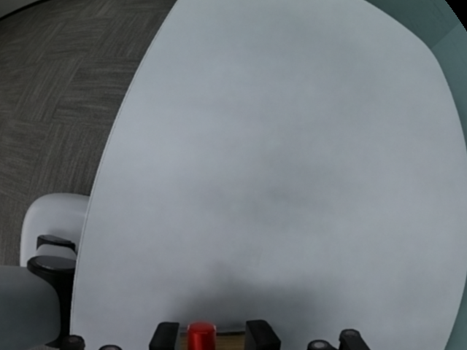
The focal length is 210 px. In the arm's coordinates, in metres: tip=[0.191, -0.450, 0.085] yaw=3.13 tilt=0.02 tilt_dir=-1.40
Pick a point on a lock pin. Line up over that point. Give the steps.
Lock pin: pixel (198, 344)
Where the gripper would land: (207, 283)
Offset right in the picture: about -0.006 m
Offset up in the picture: about -0.022 m
Picture right, in the arm's axes = (cos(yaw), sin(yaw)) = (cos(3.13), sin(3.13)) = (-1.000, 0.012)
Picture up, in the arm's axes = (-sin(yaw), cos(yaw)) = (-0.012, -1.000)
Move = offset right * picture right + offset up * picture up = -0.006 * (-1.000, 0.012) + (-0.022) * (-0.012, -1.000) = (0.006, 0.022) m
Target = tip + move = (0.191, -0.450) + (0.006, 0.022) = (0.197, -0.428) m
Length of the move = sqrt(0.006^2 + 0.022^2) = 0.023 m
Lined up before the move (within 0.02 m)? 0.023 >= 0.02, so no
